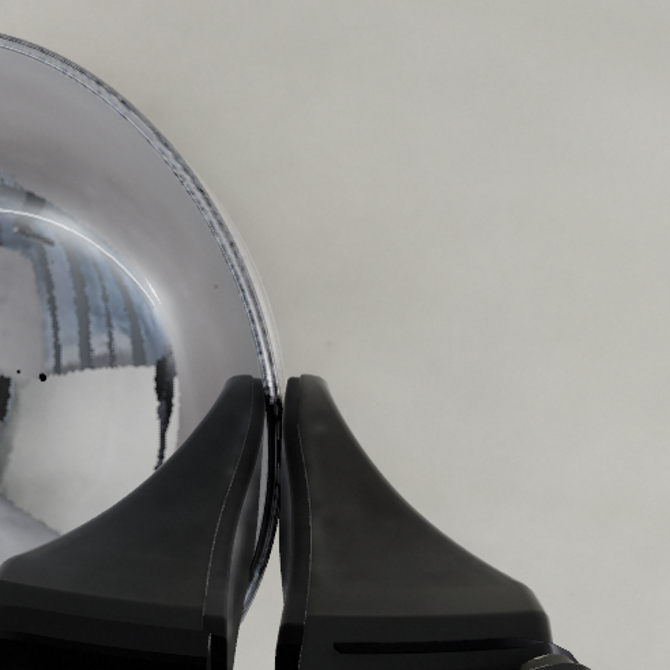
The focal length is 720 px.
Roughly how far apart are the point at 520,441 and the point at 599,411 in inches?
0.94

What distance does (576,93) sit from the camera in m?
0.181

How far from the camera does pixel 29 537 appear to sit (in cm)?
16.3

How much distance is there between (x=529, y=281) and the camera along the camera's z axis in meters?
0.188

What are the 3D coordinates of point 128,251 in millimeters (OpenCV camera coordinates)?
(-46, -18, 154)

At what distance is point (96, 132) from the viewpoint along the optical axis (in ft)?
0.437

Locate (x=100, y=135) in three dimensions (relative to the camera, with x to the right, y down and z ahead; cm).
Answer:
(-4.7, -3.9, 13.3)

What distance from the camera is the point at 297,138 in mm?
186

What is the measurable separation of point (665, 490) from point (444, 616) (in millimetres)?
165

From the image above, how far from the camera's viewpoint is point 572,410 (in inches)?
7.54

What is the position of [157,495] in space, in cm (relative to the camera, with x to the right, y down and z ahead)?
(-2.0, 1.9, 8.0)

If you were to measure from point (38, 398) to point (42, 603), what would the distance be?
125 millimetres

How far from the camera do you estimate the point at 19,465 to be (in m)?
0.167

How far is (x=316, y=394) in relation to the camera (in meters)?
0.108

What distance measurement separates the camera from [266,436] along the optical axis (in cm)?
13.5
